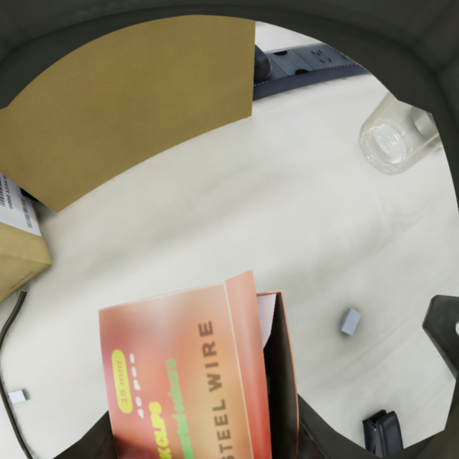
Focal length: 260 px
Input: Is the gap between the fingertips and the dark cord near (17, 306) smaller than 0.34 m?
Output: Yes.
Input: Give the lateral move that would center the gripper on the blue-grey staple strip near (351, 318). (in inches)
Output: Right by 5.1 in.
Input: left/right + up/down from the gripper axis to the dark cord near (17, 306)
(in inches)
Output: Left by 7.2 in, down by 1.3 in.
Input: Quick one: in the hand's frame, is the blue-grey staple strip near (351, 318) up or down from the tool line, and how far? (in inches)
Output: Down by 1.3 in.
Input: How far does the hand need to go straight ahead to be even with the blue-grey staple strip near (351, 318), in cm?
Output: Roughly 9.7 cm.
